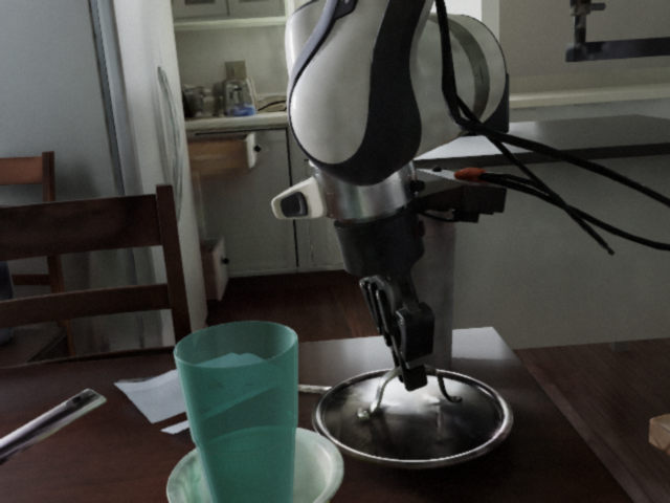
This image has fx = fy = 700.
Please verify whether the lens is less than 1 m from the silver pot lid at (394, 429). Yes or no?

Yes

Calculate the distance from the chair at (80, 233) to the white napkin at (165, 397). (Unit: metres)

0.350

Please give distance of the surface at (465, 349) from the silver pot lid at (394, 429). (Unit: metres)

0.265

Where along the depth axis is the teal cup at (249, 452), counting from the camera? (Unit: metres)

0.479

